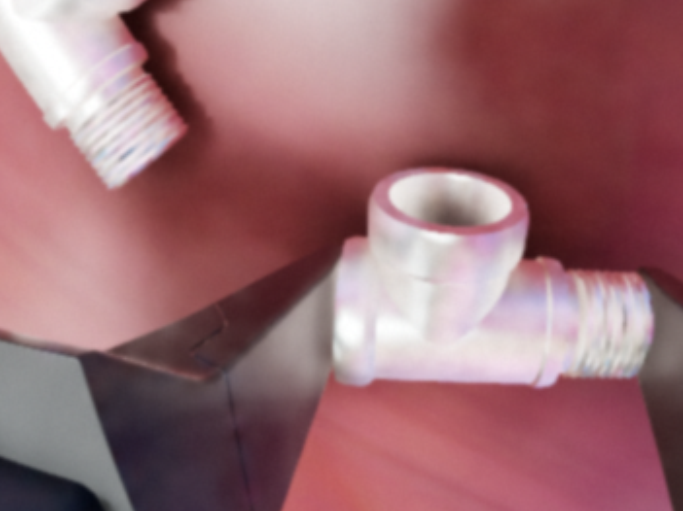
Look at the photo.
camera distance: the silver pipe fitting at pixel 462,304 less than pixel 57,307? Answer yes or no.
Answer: yes
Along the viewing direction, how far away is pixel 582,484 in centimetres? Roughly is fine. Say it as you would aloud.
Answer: fifteen centimetres
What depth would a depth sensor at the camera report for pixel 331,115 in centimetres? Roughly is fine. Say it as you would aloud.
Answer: eleven centimetres
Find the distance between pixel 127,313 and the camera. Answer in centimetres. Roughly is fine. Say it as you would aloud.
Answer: fourteen centimetres
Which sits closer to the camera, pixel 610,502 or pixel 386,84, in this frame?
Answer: pixel 386,84
